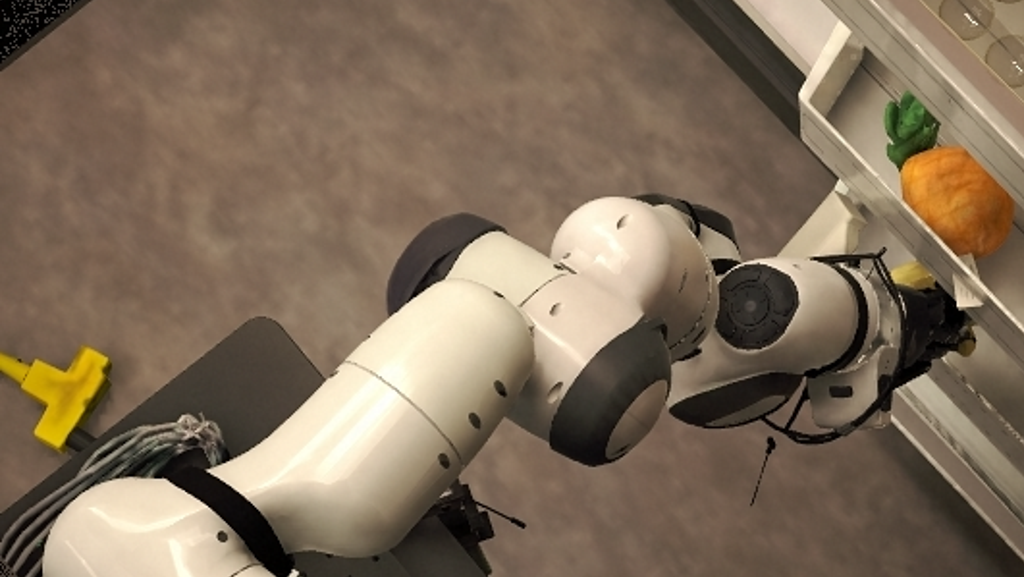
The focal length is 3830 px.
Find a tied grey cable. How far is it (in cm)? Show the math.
Location: (203, 437)
Edge pixels: (13, 523), (219, 427)
Span in pixels = sqrt((219 - 13)**2 + (523 - 427)**2) = 227 px
Physical span ~ 17.7 cm
Distance = focal length * physical span / span in pixels = 3830 * 17.7 / 227 = 298.6 cm
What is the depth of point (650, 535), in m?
3.945
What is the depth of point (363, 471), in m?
2.533
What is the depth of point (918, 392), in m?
3.751
